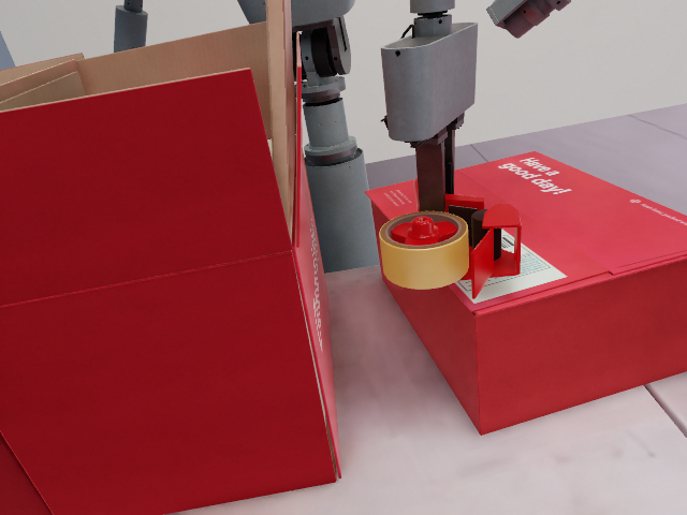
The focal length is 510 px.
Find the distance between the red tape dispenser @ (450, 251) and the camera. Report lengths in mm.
481

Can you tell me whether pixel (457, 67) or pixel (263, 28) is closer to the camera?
pixel (457, 67)

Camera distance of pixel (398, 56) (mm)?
437

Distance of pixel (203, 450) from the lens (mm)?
533

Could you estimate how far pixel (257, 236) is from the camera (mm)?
424

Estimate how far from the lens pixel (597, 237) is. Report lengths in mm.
606

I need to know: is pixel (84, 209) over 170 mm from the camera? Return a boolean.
True

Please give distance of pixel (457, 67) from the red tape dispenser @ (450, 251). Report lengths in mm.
183

